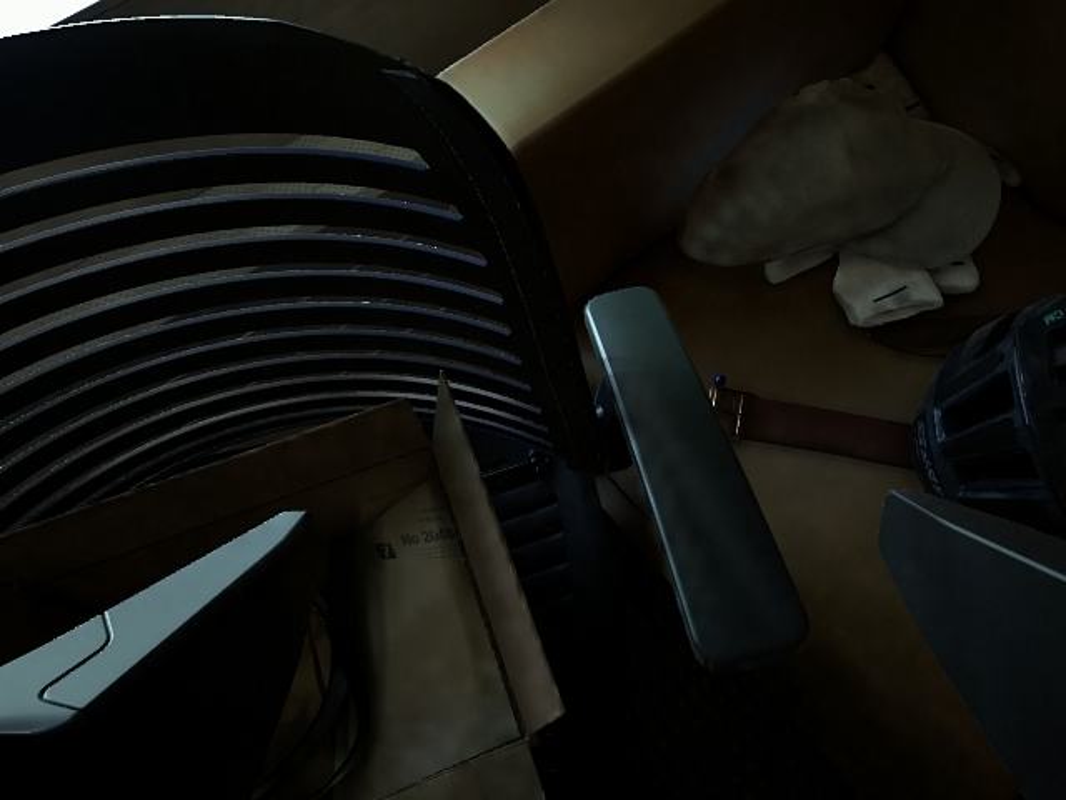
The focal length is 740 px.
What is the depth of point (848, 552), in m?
0.611
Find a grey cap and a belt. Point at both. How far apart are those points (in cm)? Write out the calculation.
Grey cap: at (760, 197), depth ≈ 63.7 cm
Belt: at (823, 427), depth ≈ 64.4 cm
Difference in the image plane ≈ 20.7 cm
Depth difference = 64.4 - 63.7 = 0.7 cm
Total distance = sqrt(difference in the image plane^2 + depth difference^2) = sqrt(20.7^2 + 0.7^2) = 20.7 cm
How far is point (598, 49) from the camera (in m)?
0.553
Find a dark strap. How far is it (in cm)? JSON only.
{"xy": [348, 665], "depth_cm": 58.4}
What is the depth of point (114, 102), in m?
0.337
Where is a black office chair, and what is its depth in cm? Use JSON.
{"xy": [50, 114], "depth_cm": 33.8}
